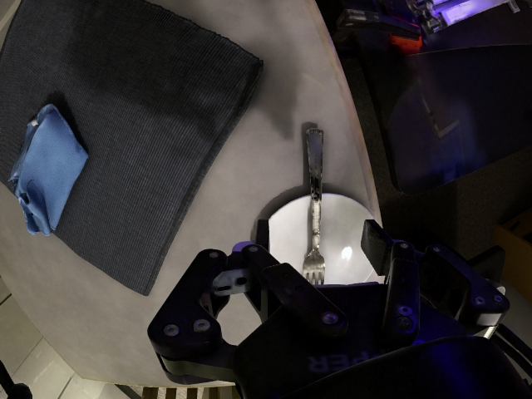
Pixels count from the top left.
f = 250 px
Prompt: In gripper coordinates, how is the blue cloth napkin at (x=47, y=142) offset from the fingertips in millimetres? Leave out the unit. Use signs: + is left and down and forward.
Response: +262, -68, +41

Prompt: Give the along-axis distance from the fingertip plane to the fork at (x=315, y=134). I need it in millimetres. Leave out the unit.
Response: 78

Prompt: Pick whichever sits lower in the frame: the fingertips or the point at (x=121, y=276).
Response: the point at (x=121, y=276)

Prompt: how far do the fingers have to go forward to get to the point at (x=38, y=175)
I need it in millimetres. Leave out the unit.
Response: 37

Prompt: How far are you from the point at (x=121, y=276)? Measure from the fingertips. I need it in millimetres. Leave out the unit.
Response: 270

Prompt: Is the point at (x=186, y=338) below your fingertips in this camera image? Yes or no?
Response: yes

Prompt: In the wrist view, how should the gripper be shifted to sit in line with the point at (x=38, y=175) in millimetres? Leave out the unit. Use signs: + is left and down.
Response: +284, -34

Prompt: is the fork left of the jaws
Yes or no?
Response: no

